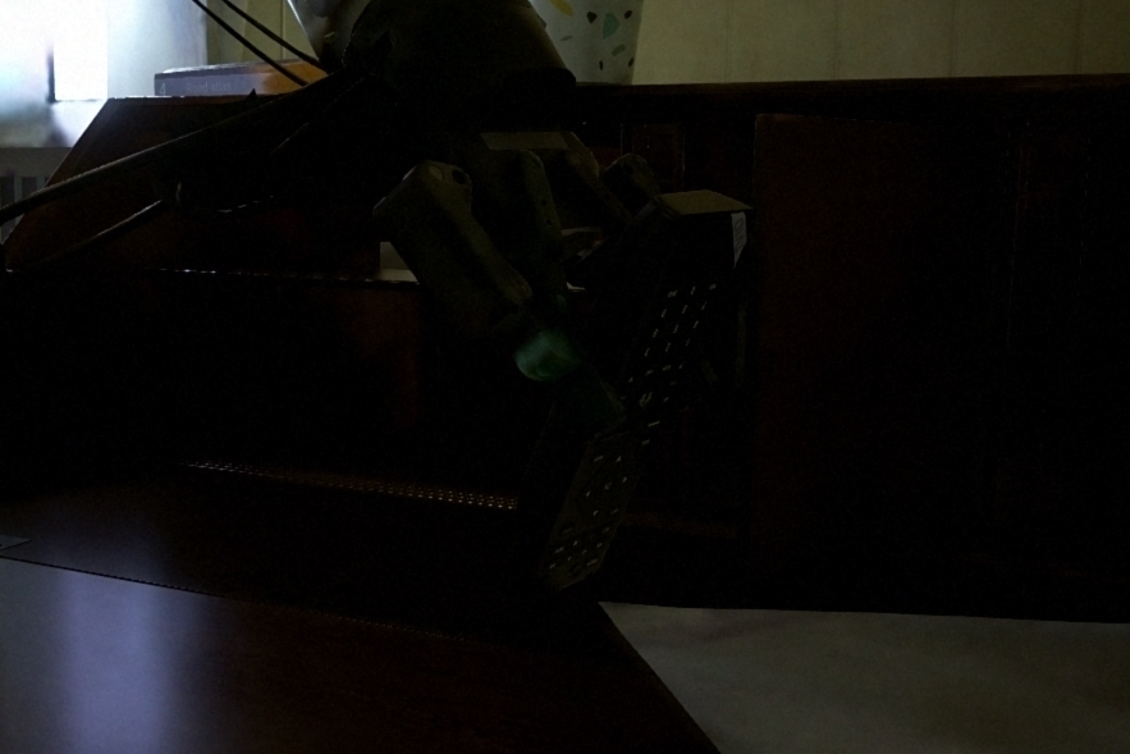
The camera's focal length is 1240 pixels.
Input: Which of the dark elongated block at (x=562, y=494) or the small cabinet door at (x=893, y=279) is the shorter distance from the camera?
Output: the dark elongated block
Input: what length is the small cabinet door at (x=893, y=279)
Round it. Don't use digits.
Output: twenty-two centimetres
